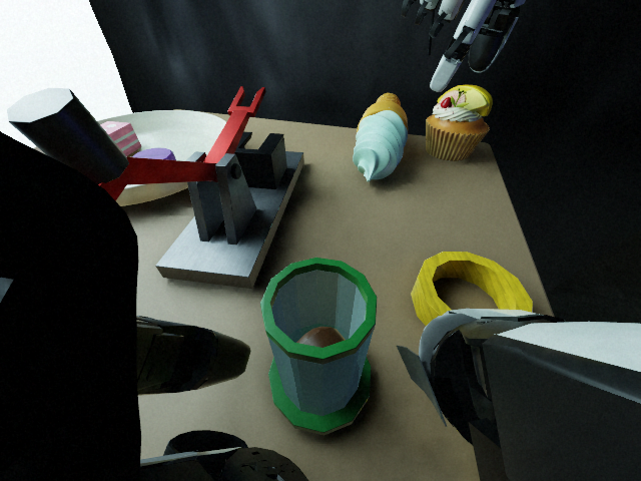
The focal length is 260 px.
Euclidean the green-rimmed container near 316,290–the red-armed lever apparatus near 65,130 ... 9.8 cm
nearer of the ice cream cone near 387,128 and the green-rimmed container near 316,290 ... The green-rimmed container
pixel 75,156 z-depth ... 8.3 cm
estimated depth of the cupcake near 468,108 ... 27.8 cm
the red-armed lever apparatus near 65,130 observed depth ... 7.7 cm
